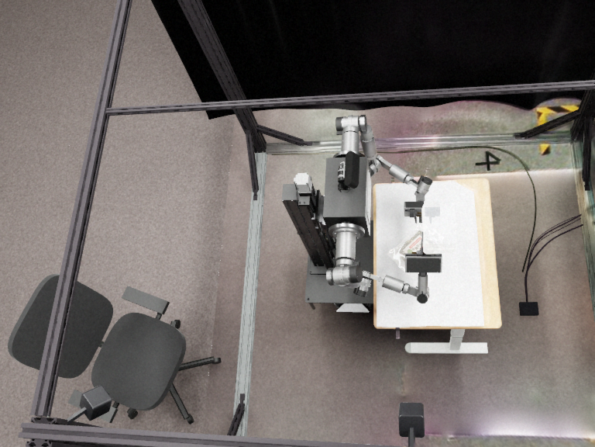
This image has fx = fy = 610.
The depth at point 333,394 is 11.5 feet.
In camera coordinates, point 261,409 has a depth of 11.6 feet.
Measured from the camera, point 353,17 is 11.7 feet away.
Measured from the camera, point 529,350 is 11.1 feet away.
The camera sees point 499,365 at a depth of 11.1 feet.
